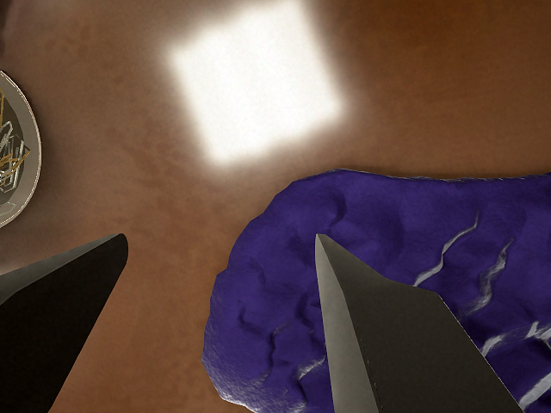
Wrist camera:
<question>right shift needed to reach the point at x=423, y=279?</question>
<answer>yes</answer>
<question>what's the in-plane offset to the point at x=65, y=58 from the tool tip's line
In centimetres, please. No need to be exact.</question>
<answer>9 to the left; 4 up</answer>
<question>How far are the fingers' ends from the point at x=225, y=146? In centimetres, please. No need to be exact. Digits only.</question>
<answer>9</answer>
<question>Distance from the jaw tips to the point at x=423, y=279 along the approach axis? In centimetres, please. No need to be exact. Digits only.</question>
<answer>5</answer>
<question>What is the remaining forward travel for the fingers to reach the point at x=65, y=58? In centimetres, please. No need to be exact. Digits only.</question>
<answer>11</answer>
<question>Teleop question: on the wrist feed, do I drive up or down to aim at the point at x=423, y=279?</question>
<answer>down</answer>
